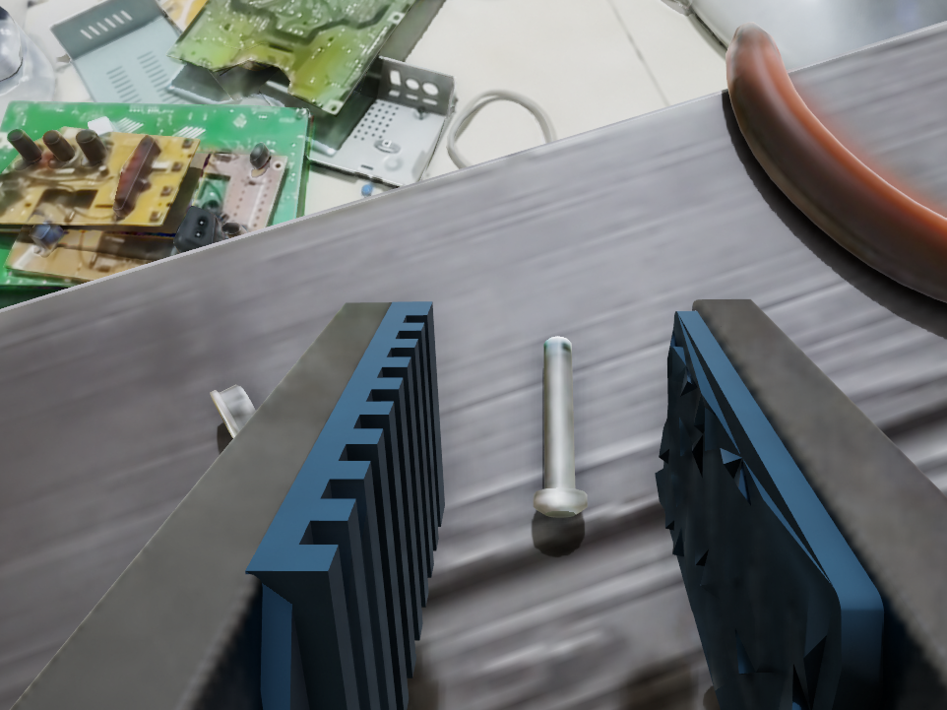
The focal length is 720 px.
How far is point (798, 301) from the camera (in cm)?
11.1
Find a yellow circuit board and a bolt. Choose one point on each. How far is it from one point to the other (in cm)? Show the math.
Yellow circuit board: at (128, 182), depth ≈ 51.6 cm
Bolt: at (556, 438), depth ≈ 9.9 cm
Difference across the image ≈ 30.8 cm
Depth difference = 51.6 - 9.9 = 41.7 cm
Straight-line distance = √(difference across the image² + depth difference²) = √(30.8² + 41.7²) = 51.8 cm
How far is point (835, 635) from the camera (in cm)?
3.4
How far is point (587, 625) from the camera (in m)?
0.095
